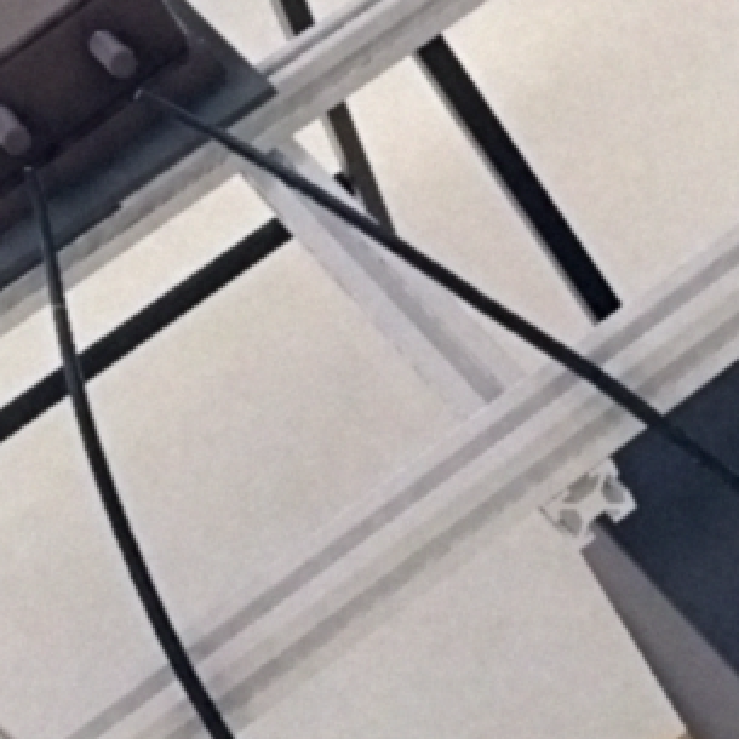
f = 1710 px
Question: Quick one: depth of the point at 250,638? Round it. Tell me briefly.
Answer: About 40 centimetres from the camera.

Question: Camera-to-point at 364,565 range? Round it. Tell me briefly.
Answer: The point at 364,565 sits about 40 centimetres away.

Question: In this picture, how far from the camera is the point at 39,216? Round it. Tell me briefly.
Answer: 53 centimetres, roughly.

